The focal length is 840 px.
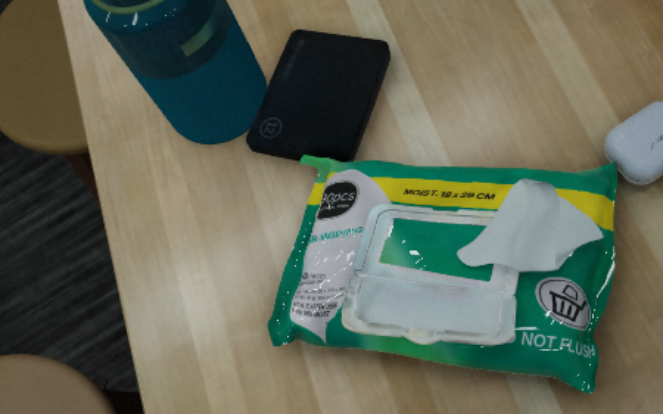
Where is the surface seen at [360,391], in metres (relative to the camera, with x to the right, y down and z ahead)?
(0.021, 0.134, 0.617)

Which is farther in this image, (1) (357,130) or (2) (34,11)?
(2) (34,11)

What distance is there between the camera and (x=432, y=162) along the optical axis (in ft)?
2.229

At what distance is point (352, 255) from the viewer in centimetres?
60.7

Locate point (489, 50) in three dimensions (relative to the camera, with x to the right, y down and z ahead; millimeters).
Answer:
(133, -131, 711)

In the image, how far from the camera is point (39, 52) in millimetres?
1228

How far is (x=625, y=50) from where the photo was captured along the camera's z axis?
68.6 centimetres

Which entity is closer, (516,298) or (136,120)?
(516,298)

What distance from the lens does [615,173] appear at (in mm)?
625

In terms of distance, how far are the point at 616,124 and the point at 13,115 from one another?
859 mm

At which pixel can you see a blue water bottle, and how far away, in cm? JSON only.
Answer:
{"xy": [193, 80], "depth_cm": 63.0}

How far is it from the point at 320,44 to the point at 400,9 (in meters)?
0.080

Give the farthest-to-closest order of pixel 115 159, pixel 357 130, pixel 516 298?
pixel 115 159
pixel 357 130
pixel 516 298

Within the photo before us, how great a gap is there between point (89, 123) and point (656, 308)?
499 mm

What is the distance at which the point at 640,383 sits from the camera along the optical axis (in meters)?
0.583

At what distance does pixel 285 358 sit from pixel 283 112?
20.5 centimetres

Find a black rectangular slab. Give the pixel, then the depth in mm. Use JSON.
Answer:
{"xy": [341, 100], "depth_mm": 696}

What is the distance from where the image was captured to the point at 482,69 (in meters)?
0.705

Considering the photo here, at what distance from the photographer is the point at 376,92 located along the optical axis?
0.703 m
